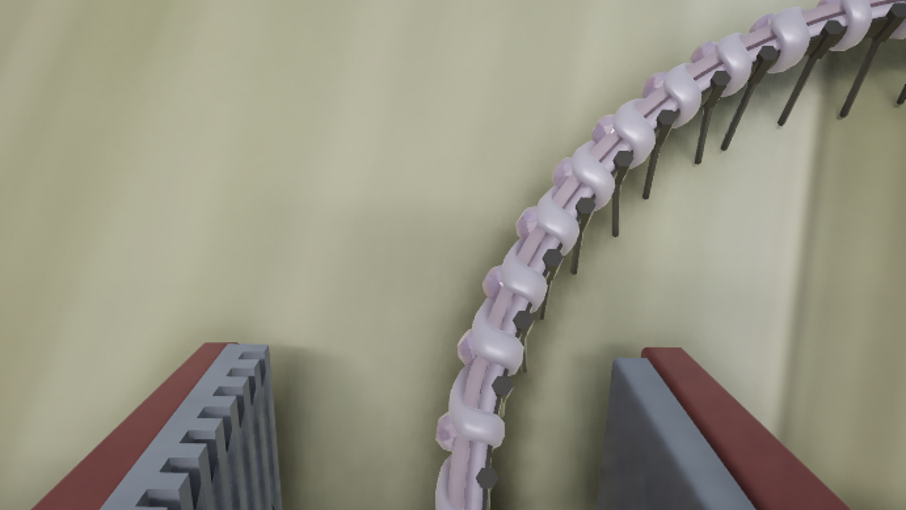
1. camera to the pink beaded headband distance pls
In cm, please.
Looks like 7.5 cm.
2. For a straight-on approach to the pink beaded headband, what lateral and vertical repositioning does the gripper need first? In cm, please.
It needs 1.6 cm to the right and 2.5 cm up.
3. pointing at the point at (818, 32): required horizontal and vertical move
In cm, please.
Slide 4.1 cm to the right and 3.8 cm up.
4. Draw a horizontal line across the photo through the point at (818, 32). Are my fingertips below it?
Yes.
